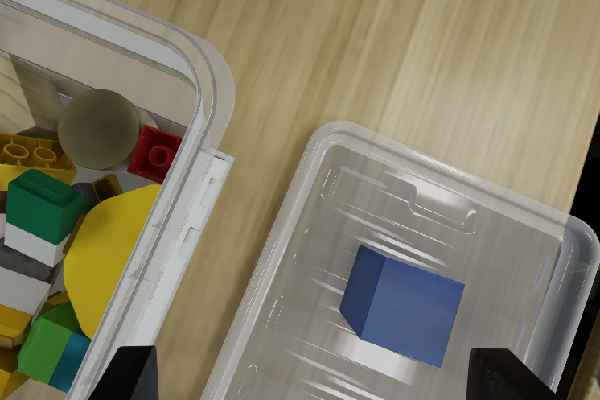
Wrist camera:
Q1. Is the beige cylinder located at (88, 138) higher or lower than the gripper's aim point in the wrist camera, and by what distance? Measure in m.
A1. up: 0.047

Q2. How should I move, left or right, to get my gripper in line with the blue block located at (400, 295)?
A2. right

Q3. I need the distance between the fingertips and the green white brick located at (37, 235). Measure in m.
A3. 0.178

